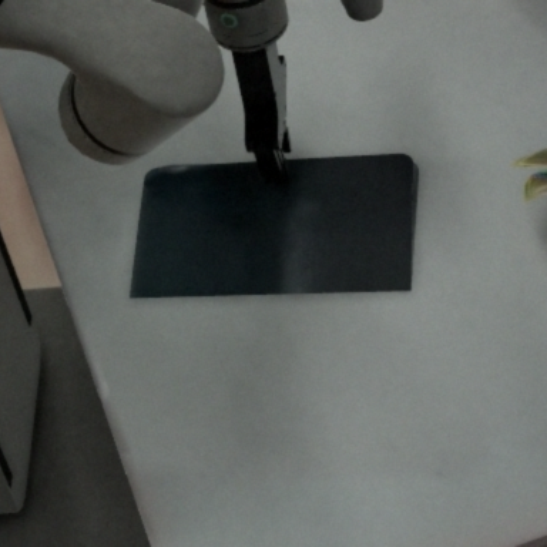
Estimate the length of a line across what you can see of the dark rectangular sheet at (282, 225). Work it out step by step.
Actual span ≈ 21.2 cm
Edges: (138, 229), (415, 222)
Span in pixels = √((415 - 138)² + (229 - 222)²) = 277 px
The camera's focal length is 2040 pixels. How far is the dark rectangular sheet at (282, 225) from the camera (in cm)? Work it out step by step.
Distance = focal length · actual span / span in pixels = 2040 · 21.2 / 277 = 156.1 cm
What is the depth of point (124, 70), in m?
1.16
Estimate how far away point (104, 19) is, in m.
1.17
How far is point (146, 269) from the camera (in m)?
1.54
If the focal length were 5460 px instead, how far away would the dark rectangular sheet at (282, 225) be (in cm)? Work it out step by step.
Distance = focal length · actual span / span in pixels = 5460 · 21.2 / 277 = 417.9 cm
